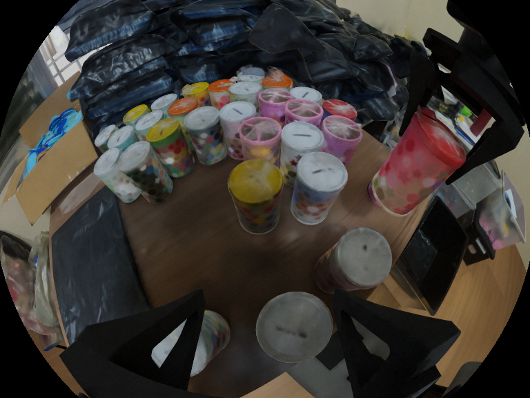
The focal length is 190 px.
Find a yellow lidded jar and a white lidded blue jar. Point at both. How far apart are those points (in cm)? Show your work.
Yellow lidded jar: pixel (250, 218), depth ≈ 22.3 cm
White lidded blue jar: pixel (311, 213), depth ≈ 24.5 cm
Difference in the image plane ≈ 7.9 cm
Depth difference = 24.5 - 22.3 = 2.2 cm
Distance = √(difference in the image plane² + depth difference²) = √(7.9² + 2.2²) = 8.2 cm
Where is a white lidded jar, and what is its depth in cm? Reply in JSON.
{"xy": [210, 151], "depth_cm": 31.0}
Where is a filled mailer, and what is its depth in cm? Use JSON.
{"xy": [231, 24], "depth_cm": 32.2}
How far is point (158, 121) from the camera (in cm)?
27.1
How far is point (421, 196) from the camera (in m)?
0.13
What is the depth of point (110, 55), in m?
0.21
